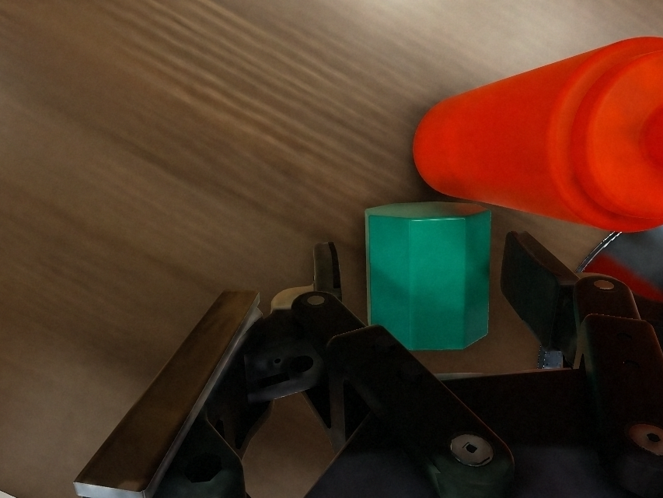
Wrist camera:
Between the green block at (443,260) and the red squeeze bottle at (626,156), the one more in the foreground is the red squeeze bottle.
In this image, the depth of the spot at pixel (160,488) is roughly 0.07 metres.
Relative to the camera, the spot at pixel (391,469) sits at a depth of 0.08 metres.
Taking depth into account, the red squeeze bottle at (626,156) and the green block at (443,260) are 0.07 metres apart.
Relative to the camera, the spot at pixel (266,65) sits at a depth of 0.17 metres.
